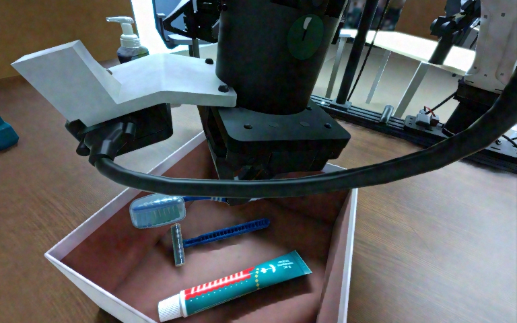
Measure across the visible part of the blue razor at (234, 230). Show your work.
True span ≈ 10.5 cm
Edges: (183, 244), (269, 221)
Span in the image = √((269 - 183)² + (244 - 221)²) = 89 px
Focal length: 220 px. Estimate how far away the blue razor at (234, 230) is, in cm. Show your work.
Distance = focal length × true span / span in the image = 220 × 10.5 / 89 = 26.0 cm
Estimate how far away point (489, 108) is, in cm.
38.8
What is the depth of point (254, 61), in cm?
9.7
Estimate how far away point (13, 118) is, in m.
0.441
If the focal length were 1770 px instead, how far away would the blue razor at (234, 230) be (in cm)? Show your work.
Distance = focal length × true span / span in the image = 1770 × 10.5 / 89 = 208.8 cm
